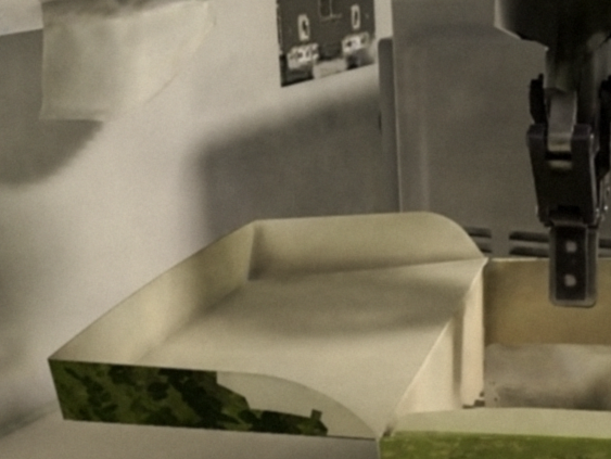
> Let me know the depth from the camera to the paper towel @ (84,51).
Depth: 776 mm.
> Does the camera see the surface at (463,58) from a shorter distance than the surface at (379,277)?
no
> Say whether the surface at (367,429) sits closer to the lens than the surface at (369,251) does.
yes
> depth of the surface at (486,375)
Roughly 661 mm from the viewpoint.
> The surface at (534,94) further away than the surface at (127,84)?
no
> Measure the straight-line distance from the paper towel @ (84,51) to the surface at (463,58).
approx 237 mm
